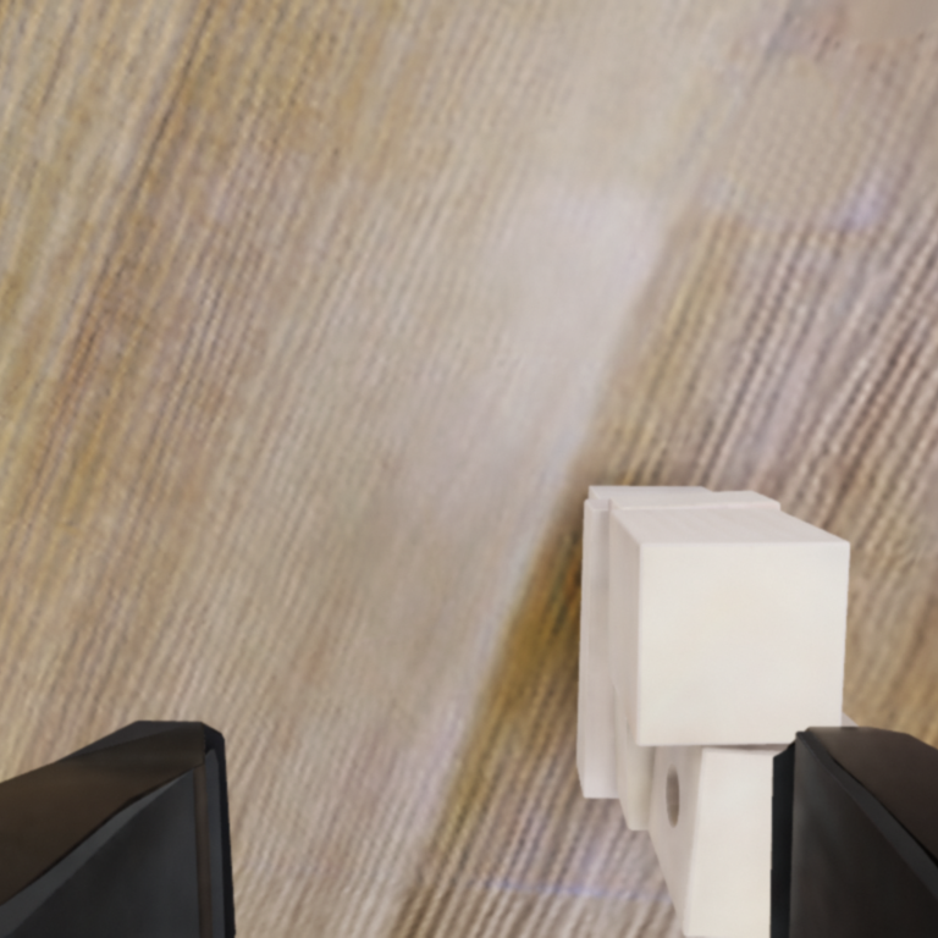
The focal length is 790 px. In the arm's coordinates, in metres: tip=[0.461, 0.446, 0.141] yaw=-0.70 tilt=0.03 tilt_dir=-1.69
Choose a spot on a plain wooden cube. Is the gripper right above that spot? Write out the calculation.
Plain wooden cube: at (699, 583)
Spot straight below the gripper: (510, 548)
Offset right in the image ≈ 0.026 m
Offset up in the image ≈ 0.016 m (measured parallel to the ground, though from here the point appears below the landing spot)
Image right, in the arm's axes = (cos(yaw), sin(yaw)) = (cos(-0.70), sin(-0.70)) = (0.765, -0.644)
Image up, in the arm's axes = (-sin(yaw), cos(yaw)) = (0.644, 0.765)
Move = offset right × image right + offset up × image up = 0.026 × (0.765, -0.644) + 0.016 × (0.644, 0.765) = (0.030, -0.005) m
Target = tip + move = (0.461, 0.446) + (0.030, -0.005) = (0.491, 0.441) m
Distance to move = √(0.030² + (-0.005)²) = 0.030 m
Lined up (within 0.02 m)? 0.030 ≥ 0.02, so no
